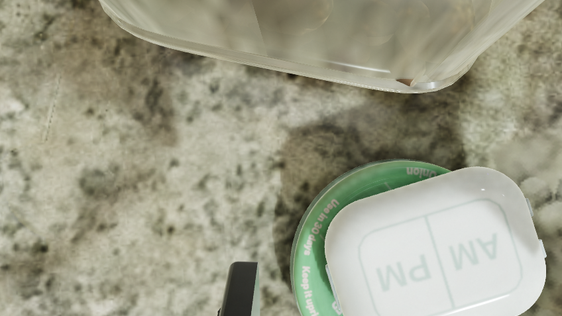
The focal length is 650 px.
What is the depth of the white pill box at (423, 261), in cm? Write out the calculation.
Real size ≈ 5.9 cm
Edges: (332, 290), (534, 228)
Size in the image = √((534 − 332)² + (290 − 228)²) = 211 px
Depth = focal length × real size ÷ size in the image = 650 × 5.9 ÷ 211 = 18.2 cm
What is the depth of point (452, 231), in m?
0.181
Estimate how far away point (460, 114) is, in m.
0.220
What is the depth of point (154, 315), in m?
0.222
